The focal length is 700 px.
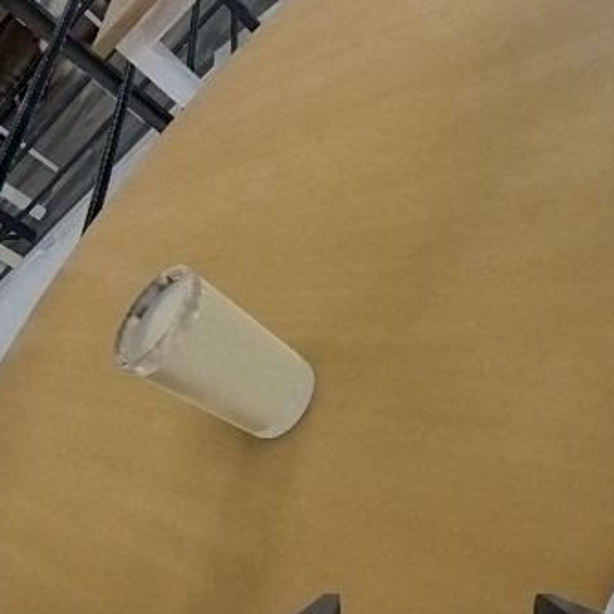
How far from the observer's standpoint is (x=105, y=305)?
2.118ft

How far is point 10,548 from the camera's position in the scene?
1.688 ft

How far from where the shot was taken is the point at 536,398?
25.5cm

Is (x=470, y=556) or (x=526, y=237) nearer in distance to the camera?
(x=470, y=556)

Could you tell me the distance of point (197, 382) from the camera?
0.321 metres

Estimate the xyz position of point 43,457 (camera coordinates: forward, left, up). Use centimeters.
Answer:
(56.2, 20.8, -12.1)

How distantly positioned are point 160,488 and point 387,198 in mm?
215

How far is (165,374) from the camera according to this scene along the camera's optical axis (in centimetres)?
31.6

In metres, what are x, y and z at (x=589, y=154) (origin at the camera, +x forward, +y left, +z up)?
(0.309, -0.124, 0.066)

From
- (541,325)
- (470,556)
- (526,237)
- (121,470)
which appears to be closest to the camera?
(470,556)

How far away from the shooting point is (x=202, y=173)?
0.648 meters

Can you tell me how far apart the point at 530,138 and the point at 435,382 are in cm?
13.4

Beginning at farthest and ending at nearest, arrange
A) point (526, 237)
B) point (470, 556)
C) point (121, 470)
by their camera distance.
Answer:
point (121, 470)
point (526, 237)
point (470, 556)

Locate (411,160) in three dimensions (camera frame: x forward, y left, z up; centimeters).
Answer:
(41.1, -6.1, 8.3)

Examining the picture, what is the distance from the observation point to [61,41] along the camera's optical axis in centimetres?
181.5

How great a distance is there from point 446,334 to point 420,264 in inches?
2.09

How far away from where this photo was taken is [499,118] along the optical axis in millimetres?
372

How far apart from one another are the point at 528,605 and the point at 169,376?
7.14 inches

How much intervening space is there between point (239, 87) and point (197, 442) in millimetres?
408

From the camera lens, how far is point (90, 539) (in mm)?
437

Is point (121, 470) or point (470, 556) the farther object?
point (121, 470)

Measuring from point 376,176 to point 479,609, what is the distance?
10.76 inches
